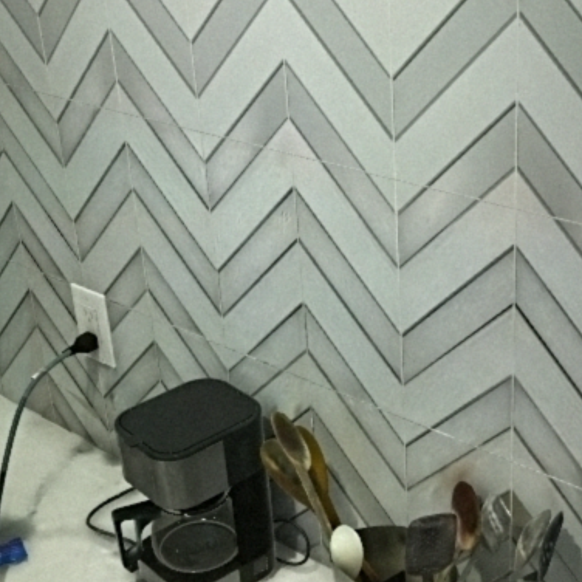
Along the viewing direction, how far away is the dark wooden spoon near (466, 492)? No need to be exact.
1.3 metres.
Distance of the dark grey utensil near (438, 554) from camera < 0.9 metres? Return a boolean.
False
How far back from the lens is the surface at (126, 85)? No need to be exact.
1.5 metres.
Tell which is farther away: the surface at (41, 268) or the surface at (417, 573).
The surface at (41, 268).
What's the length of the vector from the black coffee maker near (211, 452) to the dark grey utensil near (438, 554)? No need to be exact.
0.3 metres.
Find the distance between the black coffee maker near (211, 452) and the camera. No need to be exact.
1.5 metres.
